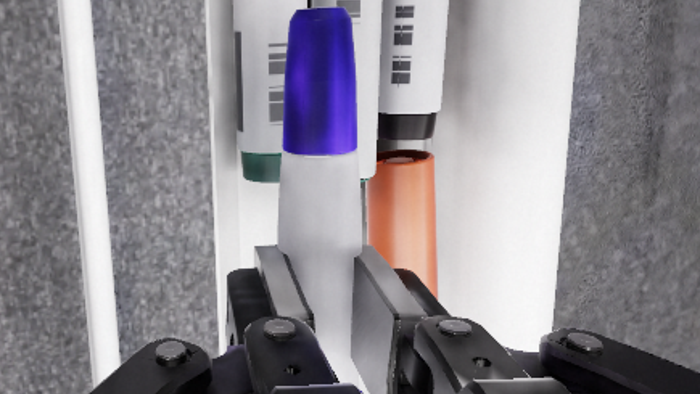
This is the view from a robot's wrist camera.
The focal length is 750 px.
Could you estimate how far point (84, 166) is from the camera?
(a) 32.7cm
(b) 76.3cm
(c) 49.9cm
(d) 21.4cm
(b)
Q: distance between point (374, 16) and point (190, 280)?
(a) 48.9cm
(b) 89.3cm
(b)
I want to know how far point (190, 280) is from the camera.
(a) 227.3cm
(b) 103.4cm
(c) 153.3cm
(b)
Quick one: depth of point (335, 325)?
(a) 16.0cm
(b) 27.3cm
(a)
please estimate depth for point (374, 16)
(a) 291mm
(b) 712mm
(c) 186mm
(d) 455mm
(c)
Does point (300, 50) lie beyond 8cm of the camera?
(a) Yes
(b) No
(a)
